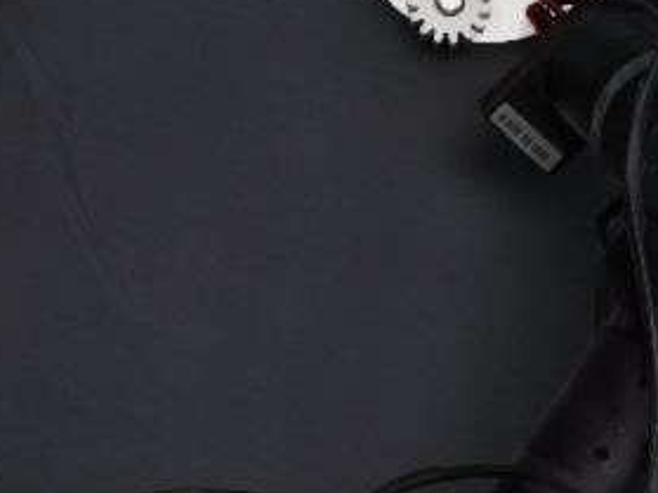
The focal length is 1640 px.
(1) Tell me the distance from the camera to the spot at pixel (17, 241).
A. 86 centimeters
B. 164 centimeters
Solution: A.
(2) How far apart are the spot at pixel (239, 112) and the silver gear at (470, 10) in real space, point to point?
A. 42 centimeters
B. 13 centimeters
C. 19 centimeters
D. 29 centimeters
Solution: B.
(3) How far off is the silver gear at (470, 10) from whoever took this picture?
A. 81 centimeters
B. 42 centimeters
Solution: A.
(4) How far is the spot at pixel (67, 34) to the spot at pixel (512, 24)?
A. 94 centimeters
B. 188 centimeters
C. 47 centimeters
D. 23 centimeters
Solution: D.
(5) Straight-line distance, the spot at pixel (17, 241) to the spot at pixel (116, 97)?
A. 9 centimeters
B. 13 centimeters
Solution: A.
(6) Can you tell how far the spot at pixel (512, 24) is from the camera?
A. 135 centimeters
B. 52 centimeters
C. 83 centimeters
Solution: C.
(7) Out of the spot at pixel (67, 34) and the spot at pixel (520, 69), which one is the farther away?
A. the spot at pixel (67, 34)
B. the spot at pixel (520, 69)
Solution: A.
